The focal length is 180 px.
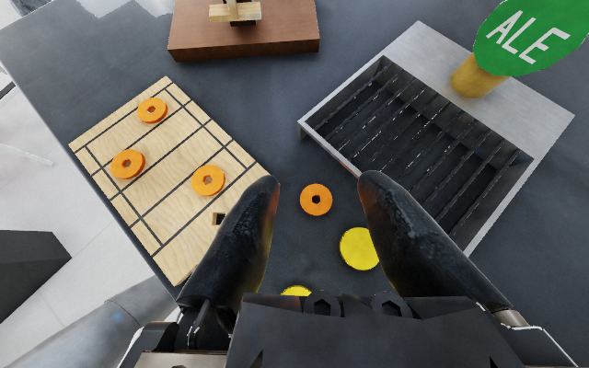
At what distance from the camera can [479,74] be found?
13.1 centimetres

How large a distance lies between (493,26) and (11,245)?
1.416 m

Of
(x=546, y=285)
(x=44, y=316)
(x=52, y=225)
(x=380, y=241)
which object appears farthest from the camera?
(x=52, y=225)

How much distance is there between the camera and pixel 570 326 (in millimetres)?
124

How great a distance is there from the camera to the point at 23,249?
739mm

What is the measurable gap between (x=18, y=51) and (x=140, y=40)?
0.439 ft

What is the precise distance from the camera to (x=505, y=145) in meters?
0.138

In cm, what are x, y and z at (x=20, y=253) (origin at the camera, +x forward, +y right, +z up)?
(72.1, -107.5, -27.3)

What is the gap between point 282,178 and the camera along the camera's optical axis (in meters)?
0.157

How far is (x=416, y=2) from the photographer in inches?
8.42

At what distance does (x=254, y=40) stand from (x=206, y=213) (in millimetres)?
171

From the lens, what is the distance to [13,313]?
0.796 meters

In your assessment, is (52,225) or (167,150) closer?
(167,150)

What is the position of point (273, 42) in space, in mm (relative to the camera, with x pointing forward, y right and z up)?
(180, -20, 139)

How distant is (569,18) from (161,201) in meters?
0.264

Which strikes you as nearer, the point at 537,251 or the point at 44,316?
the point at 537,251

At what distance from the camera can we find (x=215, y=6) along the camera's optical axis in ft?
0.526
